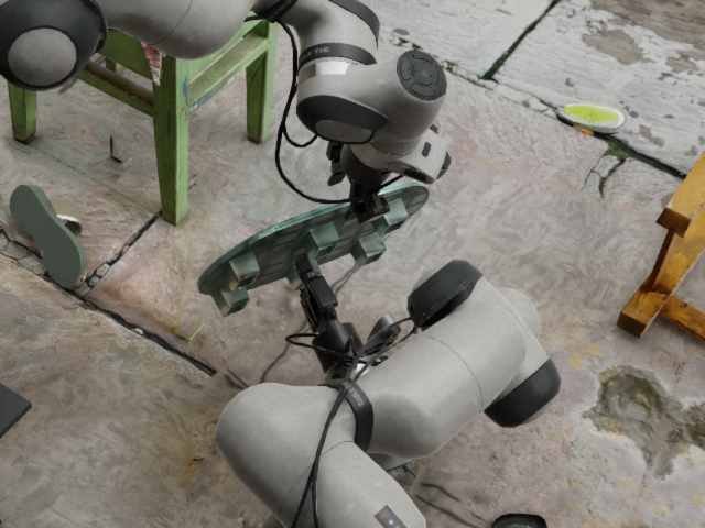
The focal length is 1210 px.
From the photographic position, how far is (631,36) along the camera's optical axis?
2924mm

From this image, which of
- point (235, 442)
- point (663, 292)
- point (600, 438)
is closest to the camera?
point (235, 442)

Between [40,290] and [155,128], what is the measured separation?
0.366 m

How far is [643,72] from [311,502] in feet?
6.347

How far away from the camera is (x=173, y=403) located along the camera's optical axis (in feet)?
6.855

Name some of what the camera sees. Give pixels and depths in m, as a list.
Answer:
- green oval board (241, 263): 1.794 m
- orange-brown wooden stool (649, 303): 2.278 m
- grey sandal (55, 234): 2.227 m

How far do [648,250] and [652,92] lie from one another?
50.4 cm

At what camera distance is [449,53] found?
280.7 cm

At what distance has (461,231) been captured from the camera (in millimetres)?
2436

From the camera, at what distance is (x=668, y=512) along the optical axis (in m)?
2.058

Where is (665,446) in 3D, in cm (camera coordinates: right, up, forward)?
(55.4, -32.2, 214.7)

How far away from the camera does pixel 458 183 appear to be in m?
2.527

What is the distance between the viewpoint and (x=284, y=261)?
6.316ft

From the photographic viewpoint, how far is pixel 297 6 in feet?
4.799

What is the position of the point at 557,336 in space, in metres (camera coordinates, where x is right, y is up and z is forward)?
(0.387, -0.136, 2.285)

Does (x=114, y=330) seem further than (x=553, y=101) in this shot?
No

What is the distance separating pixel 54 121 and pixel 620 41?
134.2cm

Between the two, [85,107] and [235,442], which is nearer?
[235,442]
